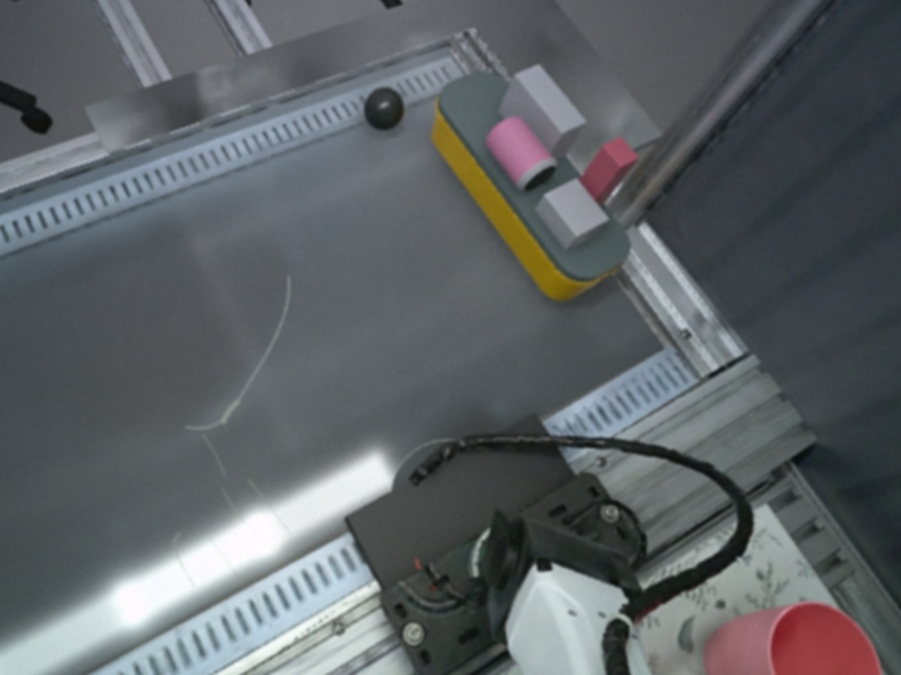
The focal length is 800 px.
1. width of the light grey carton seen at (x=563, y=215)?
44mm.
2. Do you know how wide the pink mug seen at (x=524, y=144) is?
37mm.
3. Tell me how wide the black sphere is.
40mm.
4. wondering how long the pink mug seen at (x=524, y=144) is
65mm.
